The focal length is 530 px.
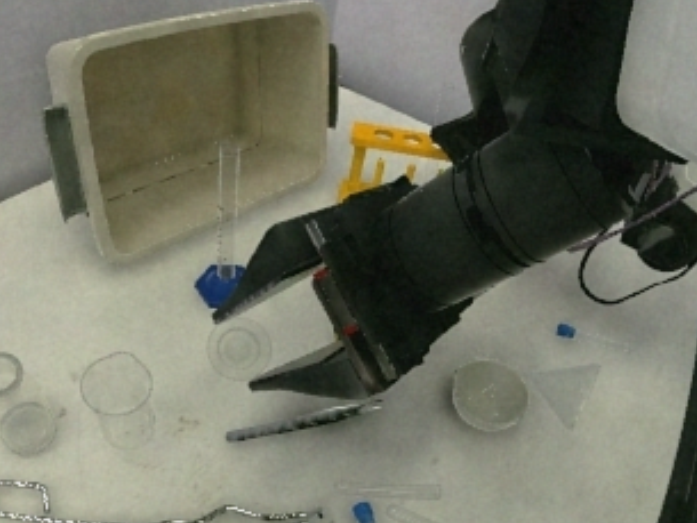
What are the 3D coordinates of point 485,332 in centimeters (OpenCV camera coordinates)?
(13.0, 6.9, 49.3)

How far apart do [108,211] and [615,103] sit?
515 mm

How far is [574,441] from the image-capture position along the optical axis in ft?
1.345

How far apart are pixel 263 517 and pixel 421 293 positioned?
203mm

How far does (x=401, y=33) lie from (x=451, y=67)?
0.103 m

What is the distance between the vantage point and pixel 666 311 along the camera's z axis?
1.803ft

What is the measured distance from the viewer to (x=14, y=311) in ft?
1.337

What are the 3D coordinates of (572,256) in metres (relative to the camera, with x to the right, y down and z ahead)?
(0.269, 0.001, 0.601)

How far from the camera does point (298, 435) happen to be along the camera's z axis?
1.262 ft

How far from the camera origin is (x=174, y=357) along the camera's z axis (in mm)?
415

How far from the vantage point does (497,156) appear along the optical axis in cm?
20.2

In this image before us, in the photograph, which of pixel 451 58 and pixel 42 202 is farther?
pixel 451 58

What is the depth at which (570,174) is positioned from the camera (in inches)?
7.05

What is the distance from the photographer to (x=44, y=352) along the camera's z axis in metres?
0.386

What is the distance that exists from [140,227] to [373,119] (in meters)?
0.414
